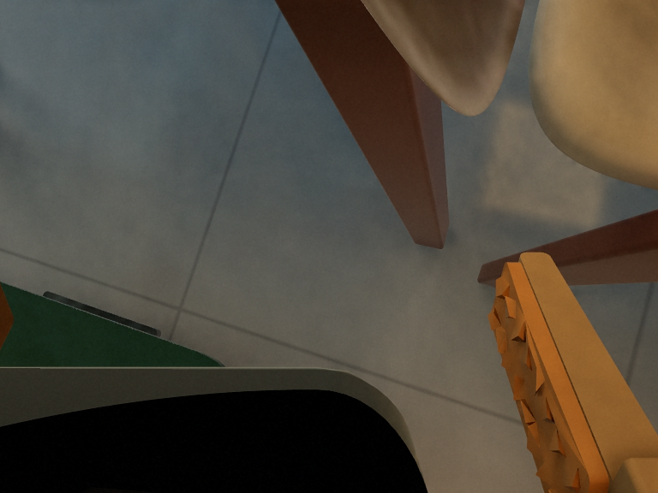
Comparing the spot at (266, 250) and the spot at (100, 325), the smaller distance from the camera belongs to the spot at (100, 325).
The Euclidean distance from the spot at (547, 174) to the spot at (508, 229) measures 8.9 cm.
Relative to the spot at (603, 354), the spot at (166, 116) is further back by 90.1 cm.
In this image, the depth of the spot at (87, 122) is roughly 100.6 cm.
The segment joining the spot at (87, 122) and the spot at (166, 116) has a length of 13.8 cm.
